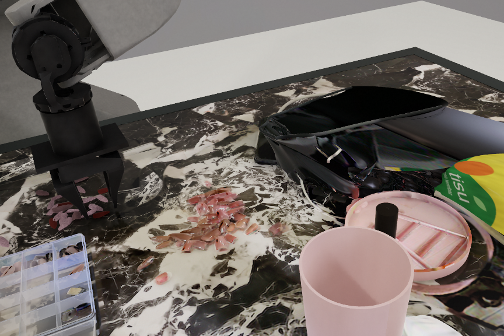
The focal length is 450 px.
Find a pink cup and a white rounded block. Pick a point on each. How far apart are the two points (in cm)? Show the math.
Pink cup: at (338, 297), depth ≈ 38.8 cm
White rounded block: at (427, 335), depth ≈ 38.8 cm
Offset in the image plane ≈ 8.3 cm
Depth offset = 38.8 − 38.8 = 0.0 cm
Straight-line distance = √(offset in the image plane² + depth offset²) = √(8.3² + 0.0²) = 8.3 cm
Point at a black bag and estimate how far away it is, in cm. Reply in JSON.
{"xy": [370, 135], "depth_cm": 57.4}
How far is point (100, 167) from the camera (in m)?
0.531
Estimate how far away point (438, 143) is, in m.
0.570
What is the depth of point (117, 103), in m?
1.206
